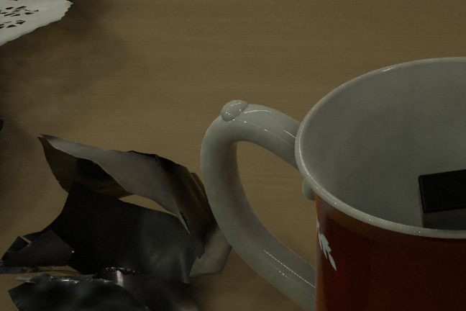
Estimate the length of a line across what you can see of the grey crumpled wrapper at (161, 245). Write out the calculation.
Physical span ~ 5.9 cm
Edge pixels: (48, 225), (227, 257)
Span in the image = sqrt((227 - 48)**2 + (257 - 225)**2) = 182 px
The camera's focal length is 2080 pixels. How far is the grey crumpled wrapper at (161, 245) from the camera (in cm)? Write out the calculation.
Distance from the camera = focal length * physical span / span in the image = 2080 * 5.9 / 182 = 67.4 cm
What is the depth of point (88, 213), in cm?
67.6
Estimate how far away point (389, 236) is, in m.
0.55
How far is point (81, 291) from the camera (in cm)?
61.9
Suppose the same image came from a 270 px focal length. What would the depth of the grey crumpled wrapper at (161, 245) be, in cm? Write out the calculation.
Distance from the camera = focal length * physical span / span in the image = 270 * 5.9 / 182 = 8.8 cm
